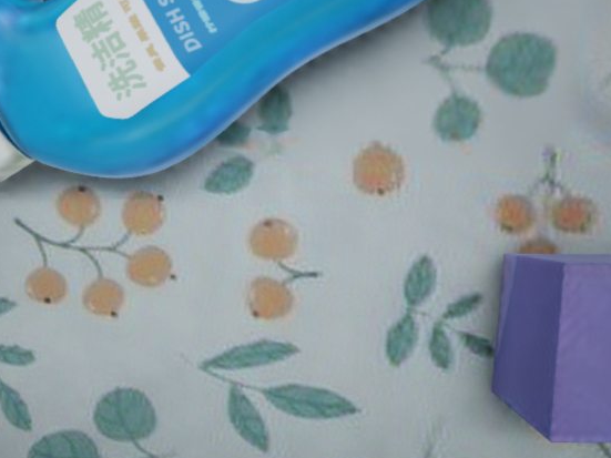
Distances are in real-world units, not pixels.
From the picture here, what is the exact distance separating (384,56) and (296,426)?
0.185 m

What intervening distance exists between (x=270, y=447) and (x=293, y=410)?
0.022 meters

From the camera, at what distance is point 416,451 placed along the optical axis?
31.4 cm

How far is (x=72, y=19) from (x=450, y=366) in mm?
230

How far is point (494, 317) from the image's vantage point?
31.3cm

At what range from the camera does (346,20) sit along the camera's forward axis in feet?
0.840

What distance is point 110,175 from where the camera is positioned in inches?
10.51

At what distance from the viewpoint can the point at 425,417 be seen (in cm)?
31.3

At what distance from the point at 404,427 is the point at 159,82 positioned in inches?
7.86

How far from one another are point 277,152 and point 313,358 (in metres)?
0.102

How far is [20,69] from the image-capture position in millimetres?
248

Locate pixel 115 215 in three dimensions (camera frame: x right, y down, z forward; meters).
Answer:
(-0.092, -0.006, 0.304)

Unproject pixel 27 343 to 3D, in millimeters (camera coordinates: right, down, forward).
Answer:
(-137, 56, 303)

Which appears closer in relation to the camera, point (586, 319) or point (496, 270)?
point (586, 319)

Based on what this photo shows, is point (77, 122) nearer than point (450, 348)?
Yes

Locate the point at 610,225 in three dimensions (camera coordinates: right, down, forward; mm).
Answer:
(148, -1, 315)

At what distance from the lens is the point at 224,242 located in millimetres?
307

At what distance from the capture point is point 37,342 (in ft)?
0.994

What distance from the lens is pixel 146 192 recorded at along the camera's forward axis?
30.5 cm

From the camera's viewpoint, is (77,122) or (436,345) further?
(436,345)
